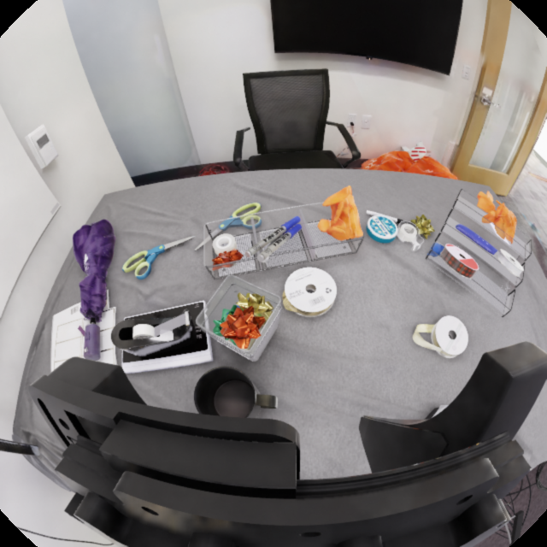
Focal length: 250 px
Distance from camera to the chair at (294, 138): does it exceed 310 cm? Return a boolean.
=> false
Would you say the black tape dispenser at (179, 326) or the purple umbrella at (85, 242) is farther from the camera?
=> the purple umbrella
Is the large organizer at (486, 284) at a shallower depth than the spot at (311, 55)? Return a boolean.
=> true
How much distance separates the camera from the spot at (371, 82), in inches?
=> It's 51.6 in away.
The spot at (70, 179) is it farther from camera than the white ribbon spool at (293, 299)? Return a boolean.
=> true
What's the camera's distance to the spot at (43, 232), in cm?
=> That's 50.7 cm.
